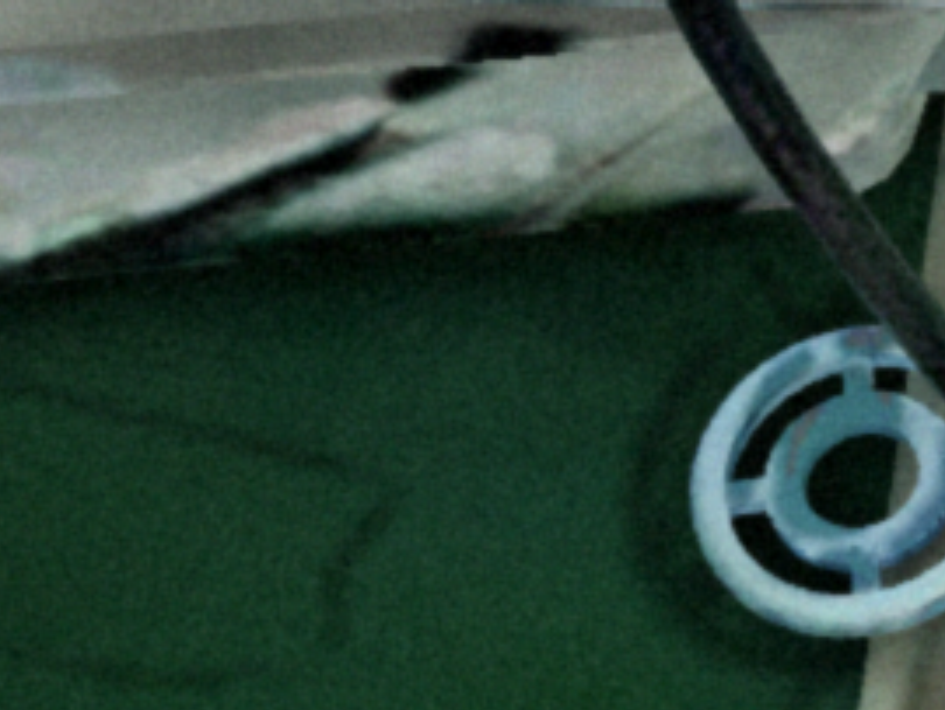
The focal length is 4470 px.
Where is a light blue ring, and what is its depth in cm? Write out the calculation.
Position in the image: (855, 355)
Opposite edges: (732, 594), (939, 416)
Span in the image = √((939 − 732)² + (594 − 416)²) = 273 px
True span ≈ 4.1 cm
Distance = focal length × true span / span in the image = 4470 × 4.1 / 273 = 67.1 cm
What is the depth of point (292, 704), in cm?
67.8
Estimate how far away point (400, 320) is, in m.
0.71
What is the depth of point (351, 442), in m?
0.70
